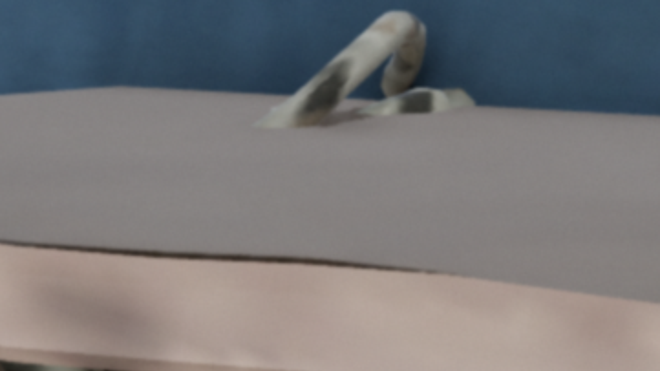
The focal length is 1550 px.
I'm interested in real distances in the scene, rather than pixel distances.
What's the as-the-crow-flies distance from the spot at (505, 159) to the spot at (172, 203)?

~0.066 m

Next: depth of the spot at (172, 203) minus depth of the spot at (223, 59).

Just about -0.138 m.

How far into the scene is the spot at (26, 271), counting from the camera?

The depth is 0.041 m.

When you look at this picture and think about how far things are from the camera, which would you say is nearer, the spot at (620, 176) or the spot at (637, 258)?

The spot at (637, 258) is closer.

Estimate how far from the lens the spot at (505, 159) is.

Roughly 0.123 m from the viewpoint.

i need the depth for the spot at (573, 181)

Approximately 0.106 m.

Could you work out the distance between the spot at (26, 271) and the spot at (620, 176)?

My estimate is 0.080 m.

